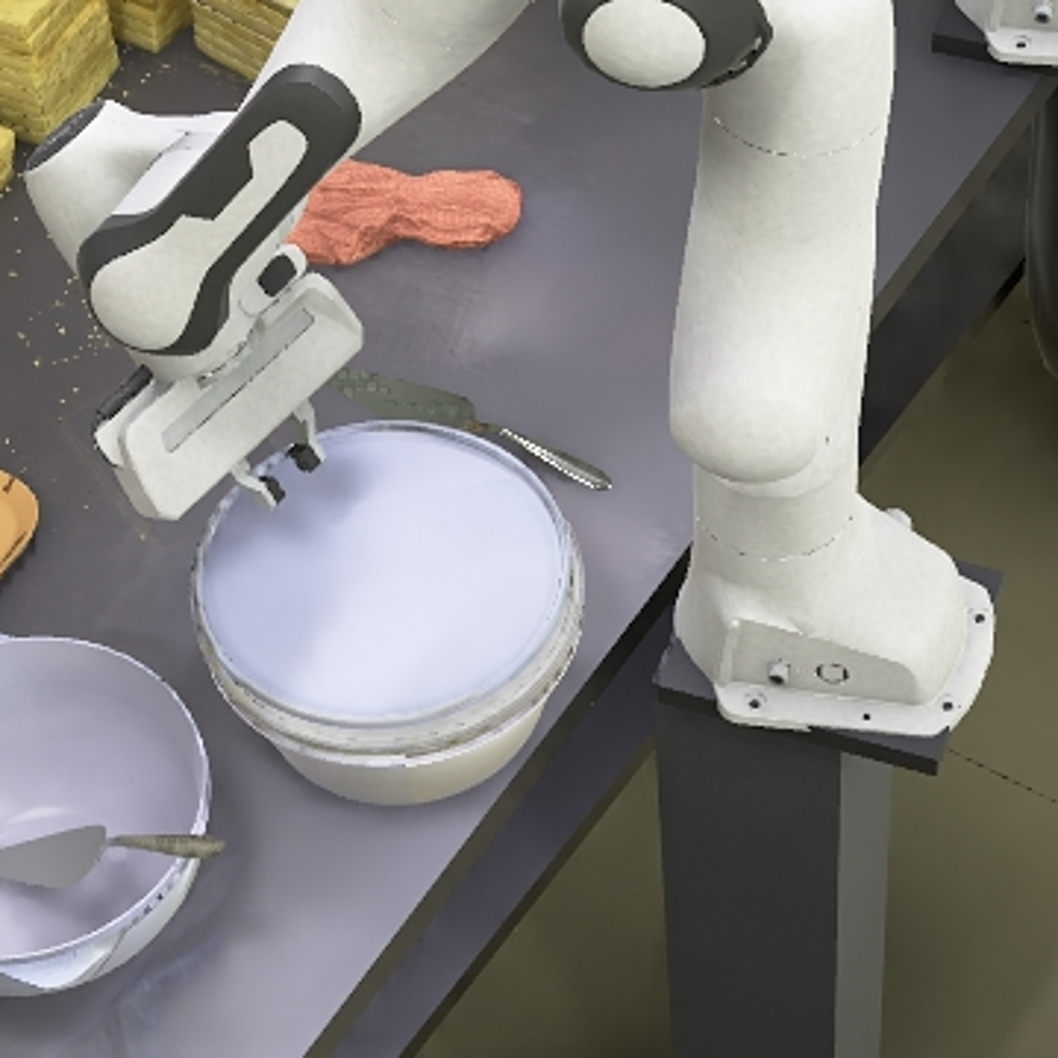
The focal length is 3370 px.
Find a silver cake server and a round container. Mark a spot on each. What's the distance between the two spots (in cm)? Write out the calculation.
Silver cake server: at (383, 389), depth ≈ 258.3 cm
Round container: at (389, 639), depth ≈ 228.4 cm
Gap across the image ≈ 18.2 cm
Depth gap = 258.3 - 228.4 = 29.9 cm
Total distance = sqrt(gap across the image^2 + depth gap^2) = sqrt(18.2^2 + 29.9^2) = 35.0 cm
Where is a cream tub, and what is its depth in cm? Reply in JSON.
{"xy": [418, 786], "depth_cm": 230.8}
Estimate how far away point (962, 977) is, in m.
3.171
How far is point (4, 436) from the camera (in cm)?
258.8
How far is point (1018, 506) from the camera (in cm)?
350.8
